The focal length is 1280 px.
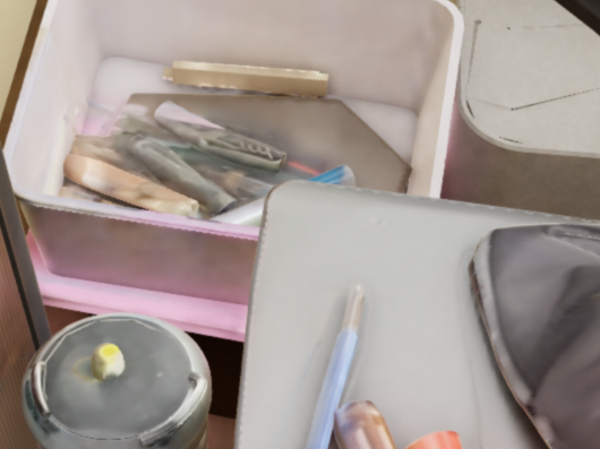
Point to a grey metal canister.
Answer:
(116, 403)

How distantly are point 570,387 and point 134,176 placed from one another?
1.756ft

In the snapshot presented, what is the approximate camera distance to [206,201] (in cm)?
97.1

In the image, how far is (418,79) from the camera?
106.8 cm

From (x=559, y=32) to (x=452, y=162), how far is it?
0.454ft

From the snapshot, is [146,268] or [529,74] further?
[529,74]

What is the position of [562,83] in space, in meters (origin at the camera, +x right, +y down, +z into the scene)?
(0.203, -0.109, 1.007)

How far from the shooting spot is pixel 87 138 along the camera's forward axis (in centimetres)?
103.6

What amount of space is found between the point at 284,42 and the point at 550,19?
216 millimetres

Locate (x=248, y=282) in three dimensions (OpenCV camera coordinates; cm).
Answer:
(-3.7, 4.2, 92.3)

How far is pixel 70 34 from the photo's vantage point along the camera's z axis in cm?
102.8

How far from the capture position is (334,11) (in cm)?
104.3

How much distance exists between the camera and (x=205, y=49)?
1091 millimetres

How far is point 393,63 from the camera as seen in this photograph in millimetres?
1065

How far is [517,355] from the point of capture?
21.49 inches

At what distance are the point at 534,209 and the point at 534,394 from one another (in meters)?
0.497
